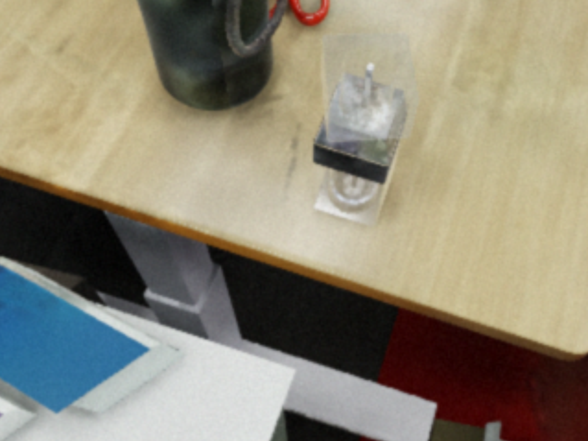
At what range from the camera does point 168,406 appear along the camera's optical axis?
1.579 feet

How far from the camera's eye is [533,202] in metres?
0.49

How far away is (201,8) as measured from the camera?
419mm

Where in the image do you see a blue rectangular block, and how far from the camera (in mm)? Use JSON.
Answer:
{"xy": [113, 362], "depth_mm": 462}

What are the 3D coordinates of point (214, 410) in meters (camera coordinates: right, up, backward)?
(-0.045, -0.116, -0.479)

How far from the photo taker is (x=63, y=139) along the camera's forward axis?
0.52 meters

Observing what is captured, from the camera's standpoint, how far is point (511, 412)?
120.3 centimetres

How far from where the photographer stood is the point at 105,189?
503mm

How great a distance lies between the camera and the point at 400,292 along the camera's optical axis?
1.540 feet

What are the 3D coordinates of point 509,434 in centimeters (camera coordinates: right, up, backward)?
(36.5, -35.3, -119.0)

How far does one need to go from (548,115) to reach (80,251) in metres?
1.00

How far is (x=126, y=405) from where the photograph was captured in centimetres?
48.3

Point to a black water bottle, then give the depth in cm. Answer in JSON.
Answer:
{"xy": [214, 41], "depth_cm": 45.0}
